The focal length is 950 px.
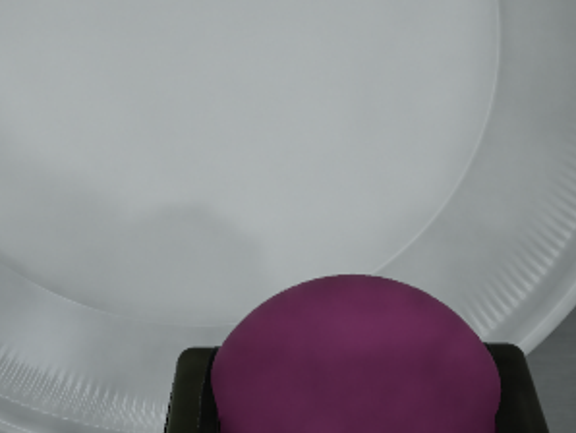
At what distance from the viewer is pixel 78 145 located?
0.243 metres

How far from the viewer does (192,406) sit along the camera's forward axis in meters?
0.109

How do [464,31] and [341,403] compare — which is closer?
[341,403]

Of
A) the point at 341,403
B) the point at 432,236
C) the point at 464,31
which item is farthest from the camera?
the point at 432,236

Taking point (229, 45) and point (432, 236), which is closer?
point (229, 45)

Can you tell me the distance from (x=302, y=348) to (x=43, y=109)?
0.501 feet

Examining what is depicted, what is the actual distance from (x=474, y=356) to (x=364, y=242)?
0.148 metres

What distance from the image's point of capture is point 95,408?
0.265 metres

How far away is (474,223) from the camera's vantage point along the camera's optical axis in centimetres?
24.6

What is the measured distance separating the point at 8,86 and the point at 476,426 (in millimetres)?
168

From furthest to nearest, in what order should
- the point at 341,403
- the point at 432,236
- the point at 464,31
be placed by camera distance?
the point at 432,236, the point at 464,31, the point at 341,403

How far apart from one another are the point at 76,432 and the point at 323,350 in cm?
17.7

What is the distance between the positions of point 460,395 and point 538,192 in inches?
5.50

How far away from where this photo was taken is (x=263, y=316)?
0.112 m

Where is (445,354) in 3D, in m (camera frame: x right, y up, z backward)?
(0.018, -0.015, -0.106)

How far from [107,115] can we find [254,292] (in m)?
0.065

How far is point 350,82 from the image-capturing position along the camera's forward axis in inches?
9.18

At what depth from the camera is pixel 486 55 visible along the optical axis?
9.02 inches

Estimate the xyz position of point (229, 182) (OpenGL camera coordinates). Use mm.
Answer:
(-15, 9, -247)

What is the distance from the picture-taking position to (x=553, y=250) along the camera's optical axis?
235 millimetres

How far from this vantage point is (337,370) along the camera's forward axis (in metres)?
0.102

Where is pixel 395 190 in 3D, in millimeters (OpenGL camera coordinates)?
(28, 7, -248)
